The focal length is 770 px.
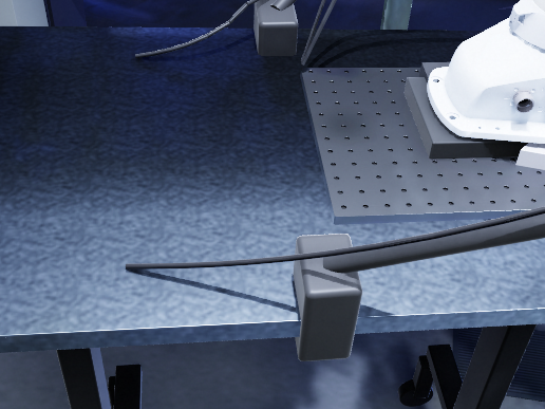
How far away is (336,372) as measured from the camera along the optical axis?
1.92 metres

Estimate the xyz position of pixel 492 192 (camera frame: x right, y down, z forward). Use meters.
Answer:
(0.261, -0.014, 0.902)

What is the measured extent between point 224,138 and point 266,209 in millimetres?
140

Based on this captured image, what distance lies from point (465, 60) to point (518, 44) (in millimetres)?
67

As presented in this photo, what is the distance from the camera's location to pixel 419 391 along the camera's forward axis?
5.920 feet

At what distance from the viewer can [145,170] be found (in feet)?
3.03

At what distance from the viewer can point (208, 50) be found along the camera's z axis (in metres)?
1.13

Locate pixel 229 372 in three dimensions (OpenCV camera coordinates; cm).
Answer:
(-10.6, 41.7, 191.2)

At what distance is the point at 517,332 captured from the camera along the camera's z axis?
1.23 m

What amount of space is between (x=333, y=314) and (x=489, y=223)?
0.18 metres

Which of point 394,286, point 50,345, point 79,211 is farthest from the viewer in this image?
point 79,211

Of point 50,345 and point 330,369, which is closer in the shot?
point 50,345

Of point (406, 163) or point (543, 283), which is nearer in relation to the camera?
point (543, 283)

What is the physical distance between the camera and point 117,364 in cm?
192.2

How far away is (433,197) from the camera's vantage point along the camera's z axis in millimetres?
892

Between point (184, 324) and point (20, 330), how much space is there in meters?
0.15

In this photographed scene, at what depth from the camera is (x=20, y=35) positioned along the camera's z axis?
1133 mm

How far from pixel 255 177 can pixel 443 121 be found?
0.24 metres

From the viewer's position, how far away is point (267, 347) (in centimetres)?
197.3

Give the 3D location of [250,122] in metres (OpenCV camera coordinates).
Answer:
(-0.028, -0.106, 1.006)

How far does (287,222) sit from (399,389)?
3.578ft

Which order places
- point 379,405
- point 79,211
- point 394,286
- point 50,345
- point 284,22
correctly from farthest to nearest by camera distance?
point 379,405, point 284,22, point 79,211, point 394,286, point 50,345

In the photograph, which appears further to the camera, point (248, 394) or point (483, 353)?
point (248, 394)
